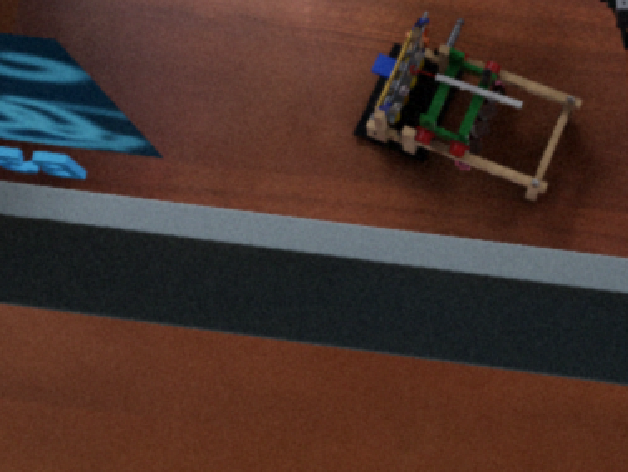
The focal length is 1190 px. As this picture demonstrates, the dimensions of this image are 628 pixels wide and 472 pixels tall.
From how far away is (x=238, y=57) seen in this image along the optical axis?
6.628ft

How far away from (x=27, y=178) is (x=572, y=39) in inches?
37.24

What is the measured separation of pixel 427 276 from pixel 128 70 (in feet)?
2.50

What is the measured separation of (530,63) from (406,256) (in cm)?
58.7

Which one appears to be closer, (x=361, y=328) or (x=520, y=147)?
(x=361, y=328)

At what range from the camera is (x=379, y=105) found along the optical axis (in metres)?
1.85

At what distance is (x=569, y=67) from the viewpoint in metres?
1.96

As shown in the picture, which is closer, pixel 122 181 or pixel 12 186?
pixel 12 186

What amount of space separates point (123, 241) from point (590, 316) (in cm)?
61.5

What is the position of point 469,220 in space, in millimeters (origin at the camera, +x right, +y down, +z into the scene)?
(254, -26, 1930)

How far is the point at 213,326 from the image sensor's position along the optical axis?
5.069 ft

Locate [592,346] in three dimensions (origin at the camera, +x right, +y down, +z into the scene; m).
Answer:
(0.353, 0.140, 1.492)

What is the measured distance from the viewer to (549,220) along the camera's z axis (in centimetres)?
191.7

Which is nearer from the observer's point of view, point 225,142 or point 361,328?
point 361,328

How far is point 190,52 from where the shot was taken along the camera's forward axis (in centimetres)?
203.0

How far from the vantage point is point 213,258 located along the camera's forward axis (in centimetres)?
156.1

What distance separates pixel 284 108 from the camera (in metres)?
2.00
